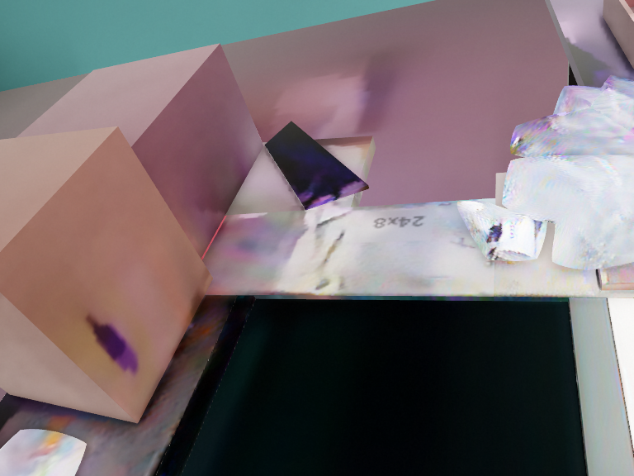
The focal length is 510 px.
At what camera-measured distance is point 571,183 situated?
2.396ft

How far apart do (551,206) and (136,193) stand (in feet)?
1.889

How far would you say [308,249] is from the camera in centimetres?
84.5

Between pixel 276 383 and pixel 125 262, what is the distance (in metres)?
0.255

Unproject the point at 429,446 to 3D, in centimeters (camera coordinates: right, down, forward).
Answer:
(12.3, 22.8, 55.9)

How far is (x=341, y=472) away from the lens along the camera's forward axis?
567 mm

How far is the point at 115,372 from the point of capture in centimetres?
65.2

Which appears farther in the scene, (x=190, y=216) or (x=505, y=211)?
(x=190, y=216)

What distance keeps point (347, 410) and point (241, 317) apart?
0.234 meters

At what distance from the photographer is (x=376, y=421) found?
0.599m

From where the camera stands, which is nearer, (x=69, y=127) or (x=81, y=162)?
(x=81, y=162)

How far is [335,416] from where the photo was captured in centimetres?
61.8

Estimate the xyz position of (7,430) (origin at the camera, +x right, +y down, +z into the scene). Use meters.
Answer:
(-0.453, 0.282, 0.747)

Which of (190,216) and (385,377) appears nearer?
(385,377)

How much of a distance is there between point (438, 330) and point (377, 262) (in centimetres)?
15.4

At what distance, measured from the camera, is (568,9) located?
116.4cm

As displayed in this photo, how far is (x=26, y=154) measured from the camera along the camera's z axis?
0.693 metres
